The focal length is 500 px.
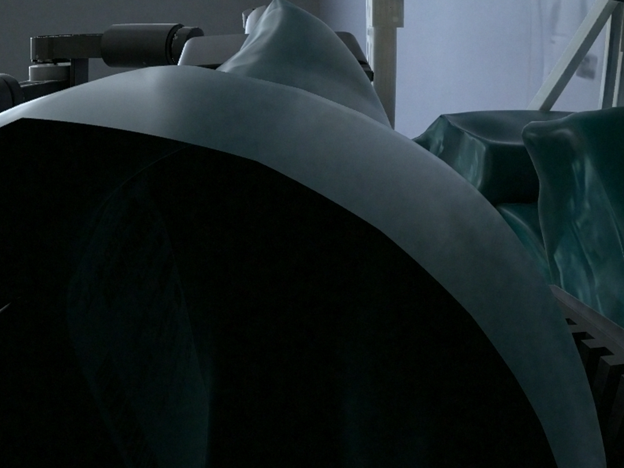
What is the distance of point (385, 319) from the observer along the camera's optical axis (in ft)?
0.51

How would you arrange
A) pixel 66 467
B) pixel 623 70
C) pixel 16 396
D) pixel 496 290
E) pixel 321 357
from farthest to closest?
pixel 623 70
pixel 321 357
pixel 66 467
pixel 16 396
pixel 496 290

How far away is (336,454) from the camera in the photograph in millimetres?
197

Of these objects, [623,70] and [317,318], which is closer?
[317,318]

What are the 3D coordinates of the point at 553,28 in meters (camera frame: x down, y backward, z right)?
(-0.406, -0.855, 0.472)

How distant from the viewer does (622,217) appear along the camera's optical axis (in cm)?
25.0

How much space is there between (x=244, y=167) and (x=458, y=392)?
176 millimetres

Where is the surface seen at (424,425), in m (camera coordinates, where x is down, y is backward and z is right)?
(0.041, -0.101, 0.025)

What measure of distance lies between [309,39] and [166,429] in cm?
12.5

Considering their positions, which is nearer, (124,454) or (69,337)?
(69,337)

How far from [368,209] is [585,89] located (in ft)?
3.08

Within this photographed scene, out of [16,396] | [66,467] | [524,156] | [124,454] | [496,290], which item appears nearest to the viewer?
[496,290]

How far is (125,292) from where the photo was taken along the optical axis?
0.407 ft

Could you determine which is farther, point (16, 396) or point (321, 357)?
point (321, 357)

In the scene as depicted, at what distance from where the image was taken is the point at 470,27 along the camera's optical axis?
1.27m

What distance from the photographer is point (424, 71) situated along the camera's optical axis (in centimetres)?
171.9

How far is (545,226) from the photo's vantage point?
34.1 cm

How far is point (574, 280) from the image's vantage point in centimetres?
29.8

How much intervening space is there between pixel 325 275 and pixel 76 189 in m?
0.18

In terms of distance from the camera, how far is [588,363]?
0.05 m

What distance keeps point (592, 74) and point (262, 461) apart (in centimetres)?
82.9

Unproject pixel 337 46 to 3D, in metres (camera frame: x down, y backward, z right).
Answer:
(-0.061, -0.157, 0.009)

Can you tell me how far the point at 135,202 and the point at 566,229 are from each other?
0.28 metres
